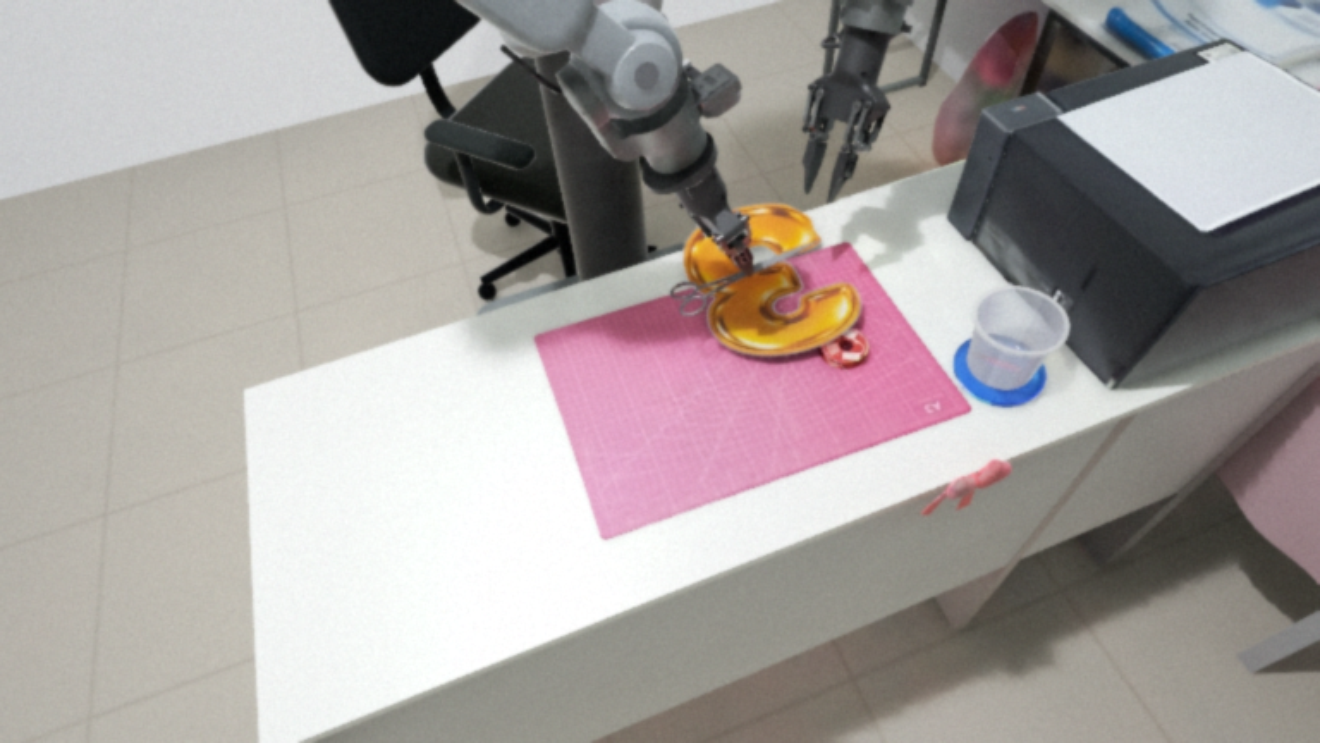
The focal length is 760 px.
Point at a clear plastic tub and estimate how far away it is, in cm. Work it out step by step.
Position in the image: (1002, 353)
Opposite edges: (972, 373), (1046, 294)
Size in the image = sqrt((1046 - 972)**2 + (373 - 294)**2) = 108 px
True size ~ 11.9 cm
Depth = focal length * true size / size in the image = 760 * 11.9 / 108 = 83.7 cm
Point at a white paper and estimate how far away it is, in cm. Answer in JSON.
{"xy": [1258, 114], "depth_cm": 88.7}
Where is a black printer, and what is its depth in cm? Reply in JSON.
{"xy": [1142, 251], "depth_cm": 78.5}
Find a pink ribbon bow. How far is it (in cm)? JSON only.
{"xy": [987, 478], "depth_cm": 82.3}
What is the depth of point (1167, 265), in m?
0.762
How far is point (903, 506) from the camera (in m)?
0.842
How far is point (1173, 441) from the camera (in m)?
1.036
